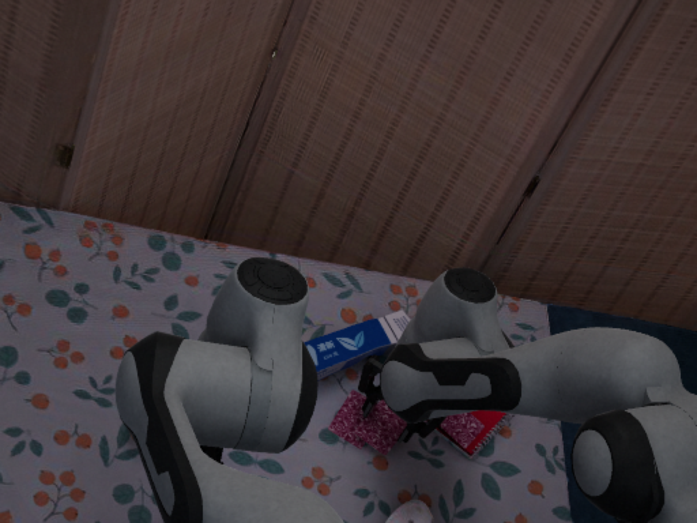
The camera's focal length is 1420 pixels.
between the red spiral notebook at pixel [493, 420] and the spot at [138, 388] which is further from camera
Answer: red spiral notebook at pixel [493, 420]
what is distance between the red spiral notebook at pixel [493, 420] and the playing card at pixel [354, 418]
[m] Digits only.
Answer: 0.22
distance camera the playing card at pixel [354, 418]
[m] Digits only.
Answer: 2.08
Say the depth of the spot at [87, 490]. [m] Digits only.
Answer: 1.87
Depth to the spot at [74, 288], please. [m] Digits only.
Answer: 2.07
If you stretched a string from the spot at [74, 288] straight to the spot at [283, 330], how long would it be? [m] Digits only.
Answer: 0.82
